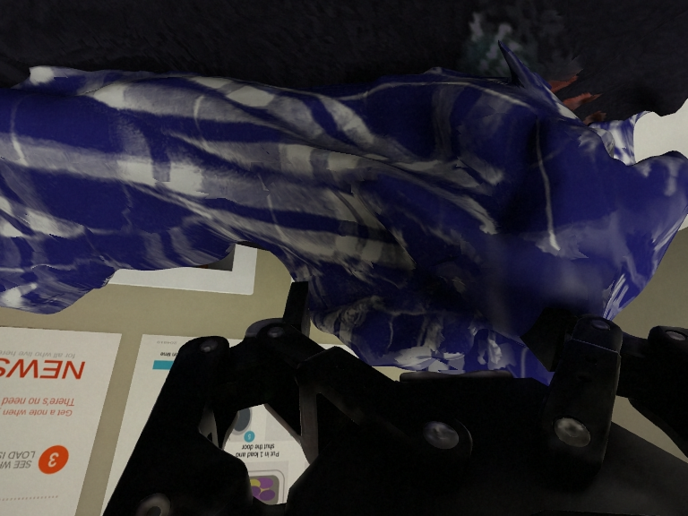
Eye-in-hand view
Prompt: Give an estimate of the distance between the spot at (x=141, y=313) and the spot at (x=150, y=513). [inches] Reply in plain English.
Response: The distance separating the spot at (x=141, y=313) and the spot at (x=150, y=513) is roughly 25.5 inches.

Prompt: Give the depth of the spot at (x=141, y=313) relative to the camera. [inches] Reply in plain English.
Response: In this image, the depth of the spot at (x=141, y=313) is roughly 24.6 inches.

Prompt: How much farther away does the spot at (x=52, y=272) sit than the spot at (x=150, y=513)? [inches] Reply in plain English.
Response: Relative to the camera, the spot at (x=52, y=272) is deeper than the spot at (x=150, y=513) by 3.7 inches.

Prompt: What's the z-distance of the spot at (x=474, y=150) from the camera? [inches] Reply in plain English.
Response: The z-distance from the camera to the spot at (x=474, y=150) is 4.7 inches.

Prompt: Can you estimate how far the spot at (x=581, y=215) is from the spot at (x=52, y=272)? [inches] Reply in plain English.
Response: Going straight from the spot at (x=52, y=272) to the spot at (x=581, y=215) covers 7.9 inches.

